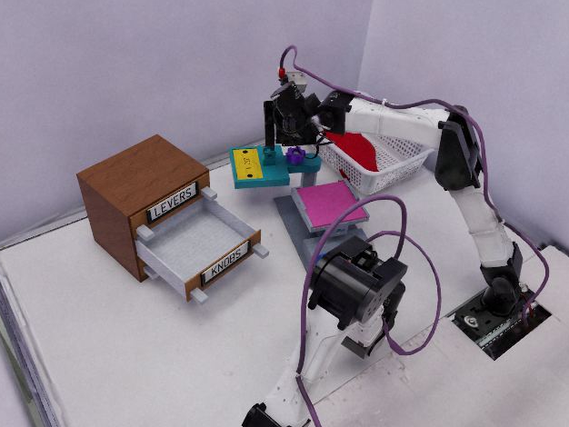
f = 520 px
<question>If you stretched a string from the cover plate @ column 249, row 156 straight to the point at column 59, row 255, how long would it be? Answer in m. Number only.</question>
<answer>0.50</answer>
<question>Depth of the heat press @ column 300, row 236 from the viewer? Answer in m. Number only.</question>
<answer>1.27</answer>
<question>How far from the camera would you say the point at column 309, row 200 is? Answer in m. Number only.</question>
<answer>1.22</answer>
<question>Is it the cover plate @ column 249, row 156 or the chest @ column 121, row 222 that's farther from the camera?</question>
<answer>cover plate</answer>
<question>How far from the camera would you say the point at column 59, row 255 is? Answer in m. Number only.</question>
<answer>1.19</answer>
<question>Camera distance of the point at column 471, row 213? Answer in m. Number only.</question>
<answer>1.00</answer>
